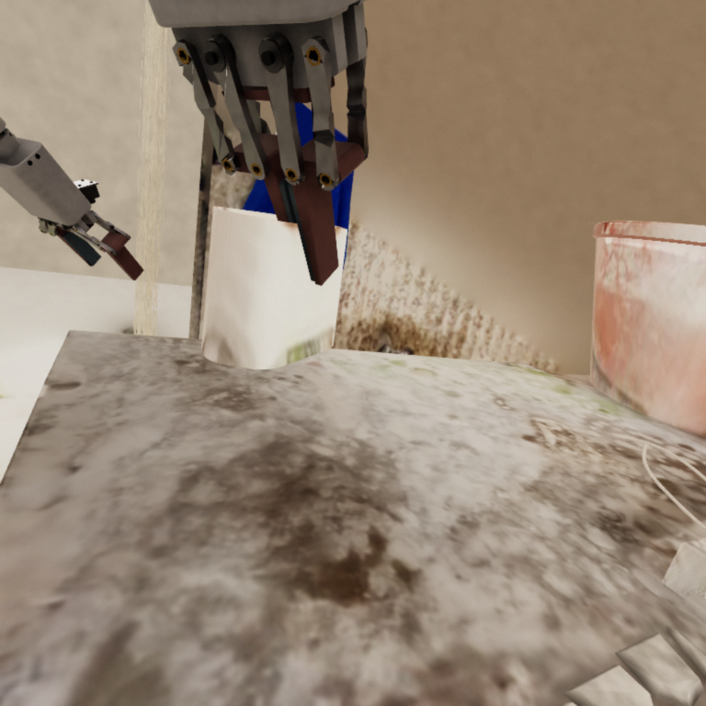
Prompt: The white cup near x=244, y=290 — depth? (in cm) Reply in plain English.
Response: The depth of the white cup near x=244, y=290 is 21.6 centimeters.

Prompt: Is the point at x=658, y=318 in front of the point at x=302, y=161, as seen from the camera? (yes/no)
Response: no

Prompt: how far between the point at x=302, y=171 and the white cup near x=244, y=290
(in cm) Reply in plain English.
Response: The distance of the point at x=302, y=171 from the white cup near x=244, y=290 is about 6.7 centimeters.

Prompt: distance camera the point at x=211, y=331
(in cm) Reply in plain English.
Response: The point at x=211, y=331 sits 22.7 centimeters from the camera.

